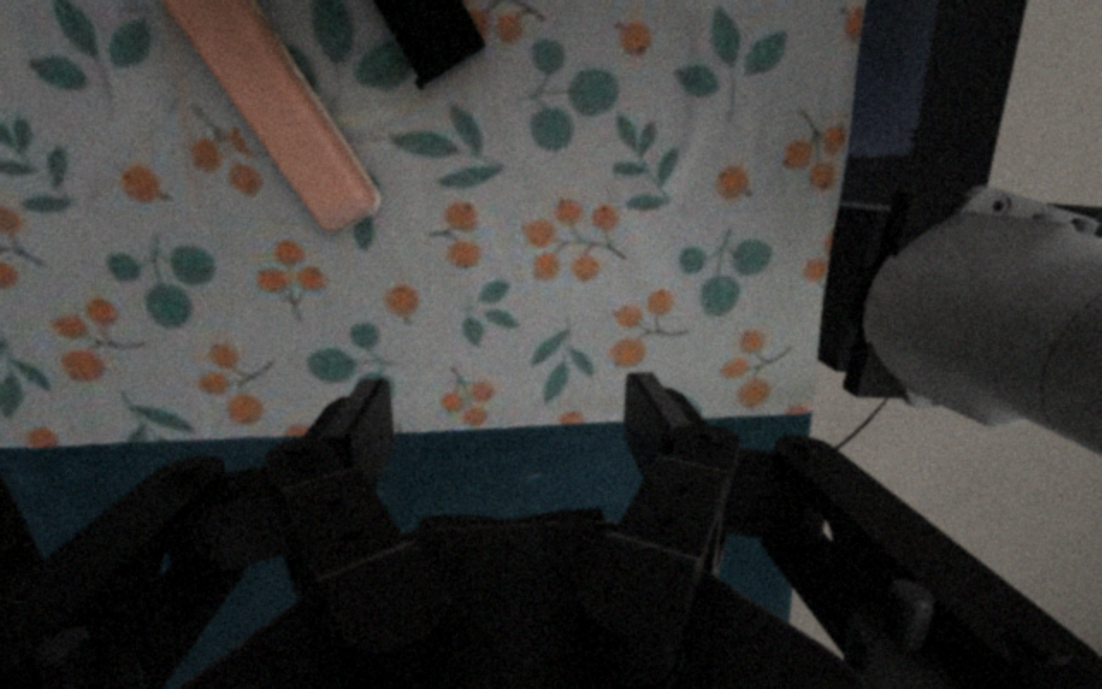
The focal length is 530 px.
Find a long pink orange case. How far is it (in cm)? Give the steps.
Pixel: (255, 90)
Opposite edges: (244, 120), (300, 81)
Size in pixels = √((300 - 244)² + (120 - 81)²) = 68 px
Real size ≈ 4.5 cm
Depth = focal length · real size / size in pixels = 530 · 4.5 / 68 = 35.1 cm
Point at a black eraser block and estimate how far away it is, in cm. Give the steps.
Pixel: (446, 40)
Opposite edges: (399, 45), (468, 10)
Size in pixels = √((468 - 399)² + (45 - 10)²) = 77 px
Real size ≈ 4.9 cm
Depth = focal length · real size / size in pixels = 530 · 4.9 / 77 = 33.7 cm
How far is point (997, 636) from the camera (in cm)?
6.4
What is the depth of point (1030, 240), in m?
0.347
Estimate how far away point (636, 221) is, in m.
0.410
